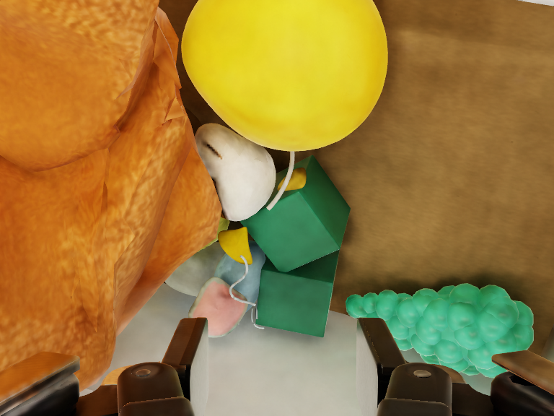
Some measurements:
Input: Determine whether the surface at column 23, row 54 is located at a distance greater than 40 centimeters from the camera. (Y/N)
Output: N
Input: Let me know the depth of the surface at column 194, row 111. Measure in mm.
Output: 269 millimeters or so.
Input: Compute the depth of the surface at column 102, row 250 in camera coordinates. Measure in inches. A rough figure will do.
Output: I'd estimate 8 inches.
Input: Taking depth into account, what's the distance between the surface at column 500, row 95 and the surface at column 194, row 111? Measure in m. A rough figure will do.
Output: Around 0.12 meters.
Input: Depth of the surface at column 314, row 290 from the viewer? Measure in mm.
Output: 267 millimeters.
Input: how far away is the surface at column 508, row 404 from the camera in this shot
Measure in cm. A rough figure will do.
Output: That's 12 centimeters.
